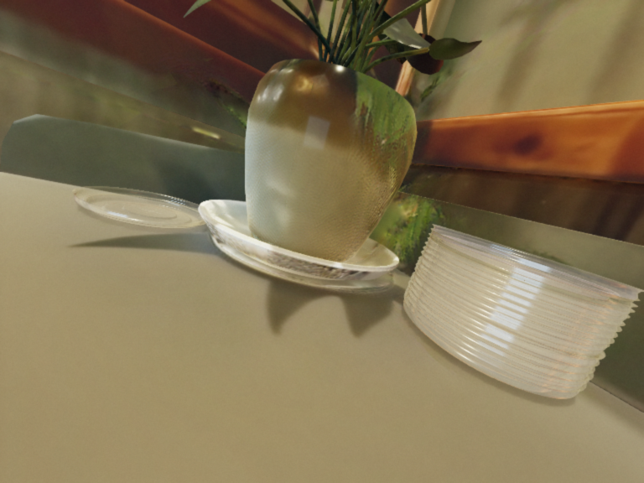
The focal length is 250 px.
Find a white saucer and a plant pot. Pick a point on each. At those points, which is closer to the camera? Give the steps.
White saucer: pixel (223, 218), depth ≈ 22.2 cm
Plant pot: pixel (340, 143), depth ≈ 14.8 cm
Compare the depths: 14.8 < 22.2
Closer to the camera: plant pot
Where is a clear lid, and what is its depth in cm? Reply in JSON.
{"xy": [175, 216], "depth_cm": 21.2}
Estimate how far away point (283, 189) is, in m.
0.163
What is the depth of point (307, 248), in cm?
17.9
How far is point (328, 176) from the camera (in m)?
0.155
